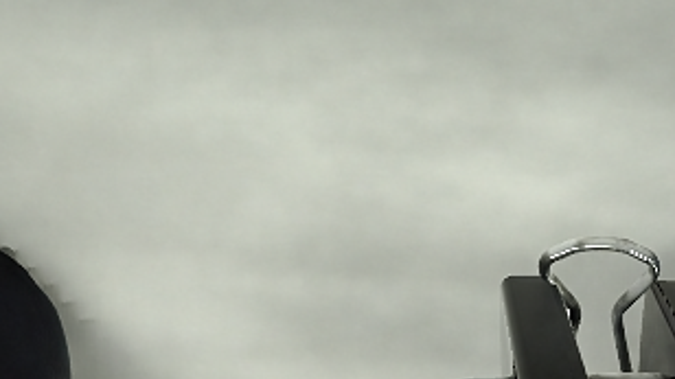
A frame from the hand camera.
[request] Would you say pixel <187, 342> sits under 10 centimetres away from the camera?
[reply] No
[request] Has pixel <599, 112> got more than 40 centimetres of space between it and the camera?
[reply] No
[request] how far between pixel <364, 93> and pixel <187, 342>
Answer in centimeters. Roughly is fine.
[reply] ~7 centimetres
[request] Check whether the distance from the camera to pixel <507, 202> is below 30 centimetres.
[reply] Yes
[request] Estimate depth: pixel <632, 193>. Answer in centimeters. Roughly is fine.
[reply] ~20 centimetres
